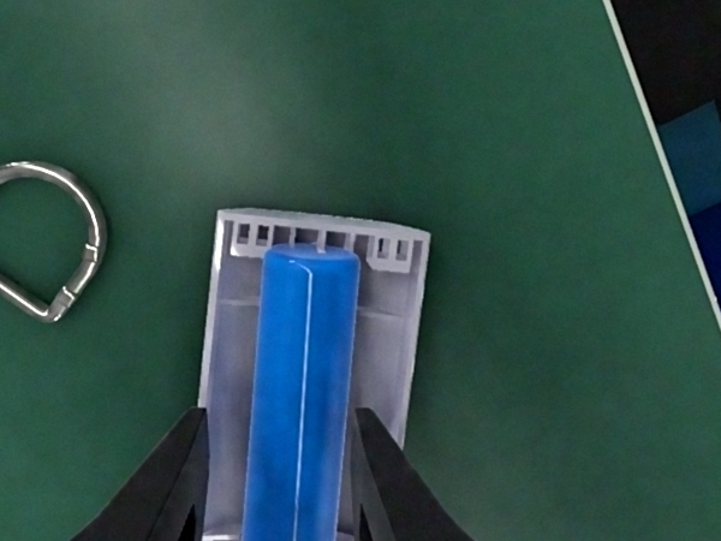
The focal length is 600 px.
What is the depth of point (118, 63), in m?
0.118
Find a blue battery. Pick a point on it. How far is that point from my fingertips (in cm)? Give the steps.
Where the fingertips would meet: pixel (280, 434), depth ≈ 10.6 cm
Blue battery: pixel (276, 488), depth ≈ 10.9 cm
Ahead = object depth − fingertip depth = 10.9 − 10.6 = 0.3 cm
Right of the fingertips ≈ -0.1 cm
Down from the fingertips ≈ 1.1 cm
Distance = √(ahead² + right² + down²) = √(0.3² + (-0.1)² + 1.1²) = 1.1 cm
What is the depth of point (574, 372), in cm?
13.7
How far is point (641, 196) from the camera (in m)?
0.129
